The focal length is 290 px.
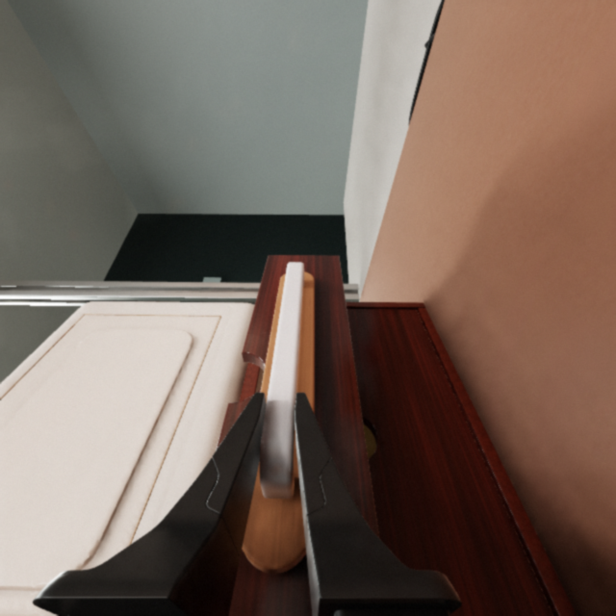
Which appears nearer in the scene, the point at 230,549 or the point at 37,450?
the point at 230,549

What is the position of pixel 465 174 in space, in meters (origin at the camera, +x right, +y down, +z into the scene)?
(0.150, -0.127, 0.271)

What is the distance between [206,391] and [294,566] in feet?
0.553

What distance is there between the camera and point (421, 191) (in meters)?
0.382

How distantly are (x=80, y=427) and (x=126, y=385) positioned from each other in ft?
0.141

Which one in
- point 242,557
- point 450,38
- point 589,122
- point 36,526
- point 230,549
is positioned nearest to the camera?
point 230,549

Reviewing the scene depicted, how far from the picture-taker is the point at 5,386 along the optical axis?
0.258 m

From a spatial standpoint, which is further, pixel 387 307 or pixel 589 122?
pixel 387 307

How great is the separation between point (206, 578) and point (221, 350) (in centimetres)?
23.1

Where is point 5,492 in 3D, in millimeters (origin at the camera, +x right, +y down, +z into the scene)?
(-200, 122, 188)

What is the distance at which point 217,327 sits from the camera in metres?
0.321

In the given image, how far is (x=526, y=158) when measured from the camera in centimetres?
19.3

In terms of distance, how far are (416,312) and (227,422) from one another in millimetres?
272

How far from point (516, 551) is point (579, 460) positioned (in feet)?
0.238

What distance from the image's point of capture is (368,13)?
2.793 ft

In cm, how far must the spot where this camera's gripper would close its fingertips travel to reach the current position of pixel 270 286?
15.3

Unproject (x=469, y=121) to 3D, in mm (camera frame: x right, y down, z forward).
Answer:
(150, -173, 266)

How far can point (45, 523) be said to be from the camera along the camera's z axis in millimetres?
175

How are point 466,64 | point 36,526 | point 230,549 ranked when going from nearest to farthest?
point 230,549 → point 36,526 → point 466,64

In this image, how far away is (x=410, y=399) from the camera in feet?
0.845

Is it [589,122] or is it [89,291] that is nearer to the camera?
[589,122]

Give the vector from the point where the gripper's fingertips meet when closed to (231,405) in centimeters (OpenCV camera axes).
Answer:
(-3.2, 1.6, 3.9)

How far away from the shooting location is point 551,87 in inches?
6.83

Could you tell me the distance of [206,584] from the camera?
72 millimetres

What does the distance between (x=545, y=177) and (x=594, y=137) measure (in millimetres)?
32

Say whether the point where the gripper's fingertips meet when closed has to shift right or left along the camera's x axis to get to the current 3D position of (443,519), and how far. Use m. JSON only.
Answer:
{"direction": "right", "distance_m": 0.102}

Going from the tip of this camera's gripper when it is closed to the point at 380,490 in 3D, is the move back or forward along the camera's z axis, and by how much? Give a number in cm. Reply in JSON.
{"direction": "forward", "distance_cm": 7.1}
